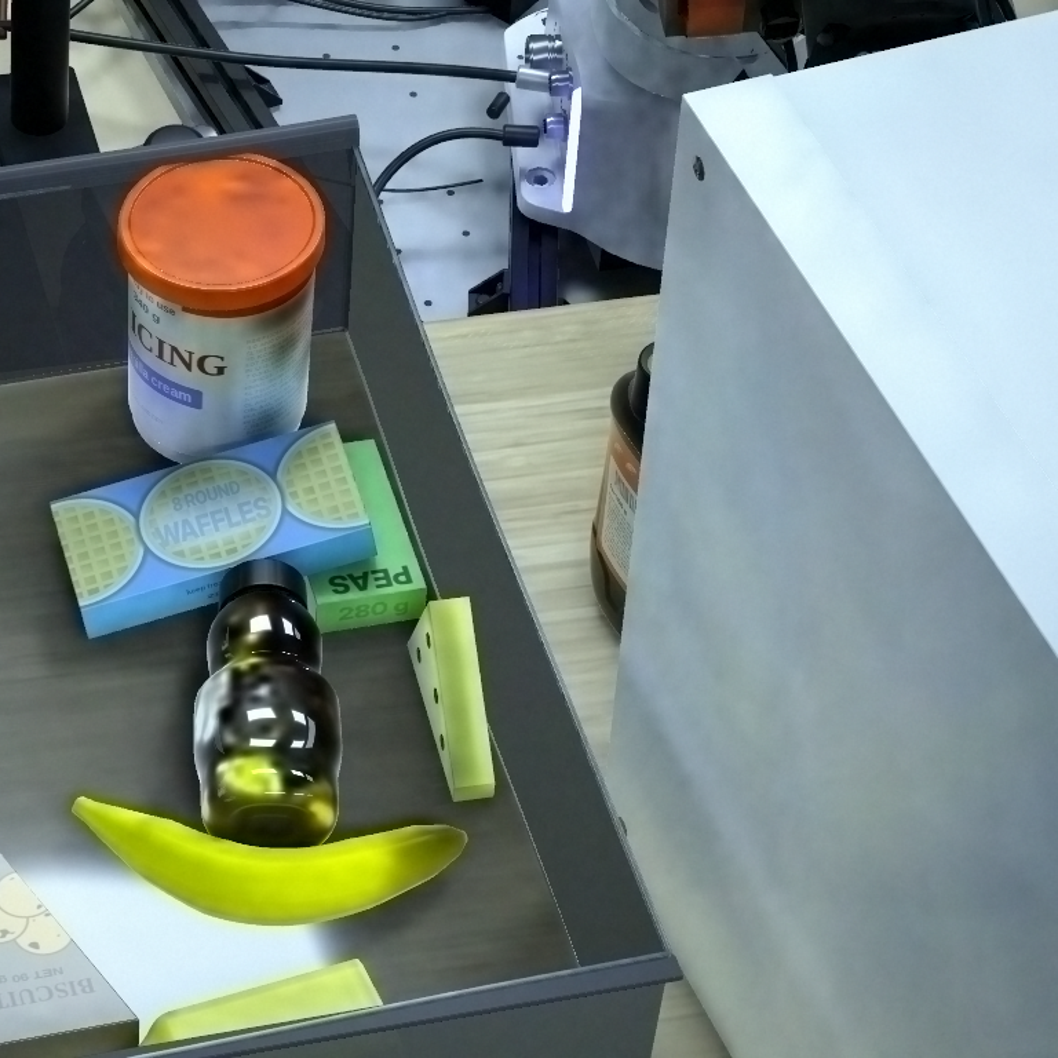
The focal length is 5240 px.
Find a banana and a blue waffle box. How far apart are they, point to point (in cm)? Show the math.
Banana: at (400, 856), depth ≈ 218.4 cm
Blue waffle box: at (127, 542), depth ≈ 230.7 cm
Difference in the image plane ≈ 17.7 cm
Depth difference = 230.7 - 218.4 = 12.3 cm
Total distance = √(difference in the image plane² + depth difference²) = √(17.7² + 12.3²) = 21.6 cm
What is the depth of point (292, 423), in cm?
237.8
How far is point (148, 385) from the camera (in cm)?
235.4
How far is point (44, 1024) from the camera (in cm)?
209.6
